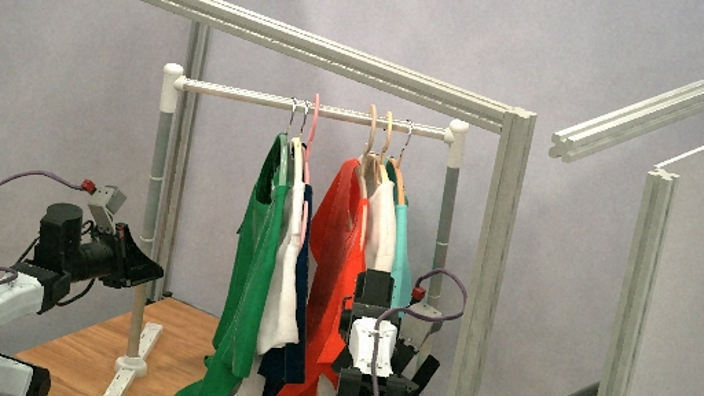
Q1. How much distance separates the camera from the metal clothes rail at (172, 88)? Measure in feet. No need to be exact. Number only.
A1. 14

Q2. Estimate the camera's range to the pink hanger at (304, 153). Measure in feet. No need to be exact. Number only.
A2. 15

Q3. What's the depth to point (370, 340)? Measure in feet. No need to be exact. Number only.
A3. 12

